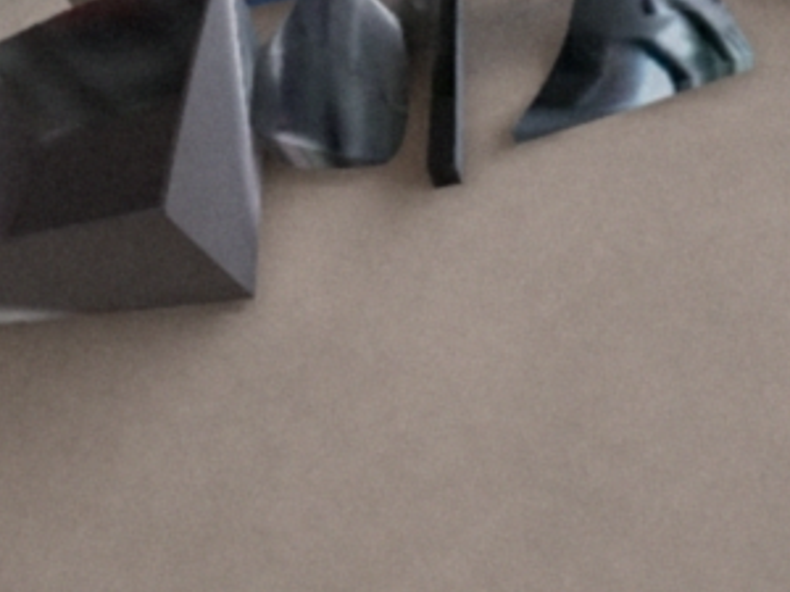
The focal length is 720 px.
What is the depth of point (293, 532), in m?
0.29
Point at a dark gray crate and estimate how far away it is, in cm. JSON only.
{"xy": [80, 156], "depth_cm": 53.4}
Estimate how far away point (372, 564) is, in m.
0.27
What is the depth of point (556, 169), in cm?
36.5
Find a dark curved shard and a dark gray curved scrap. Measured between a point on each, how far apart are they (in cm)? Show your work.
Dark curved shard: pixel (635, 48), depth ≈ 38.7 cm
Dark gray curved scrap: pixel (330, 111), depth ≈ 42.5 cm
Difference in the image plane ≈ 18.0 cm
Depth difference = 42.5 − 38.7 = 3.8 cm
Straight-line distance = √(difference in the image plane² + depth difference²) = √(18.0² + 3.8²) = 18.4 cm
